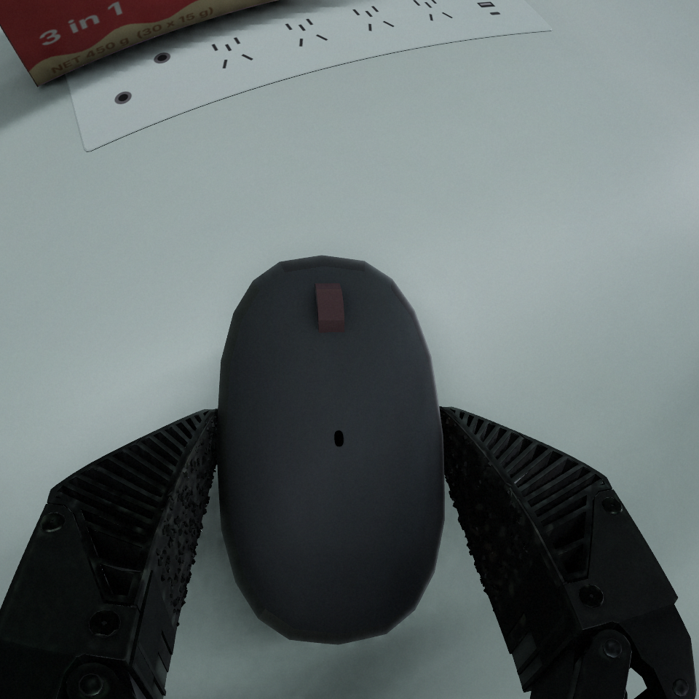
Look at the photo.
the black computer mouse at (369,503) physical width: 5.6 cm
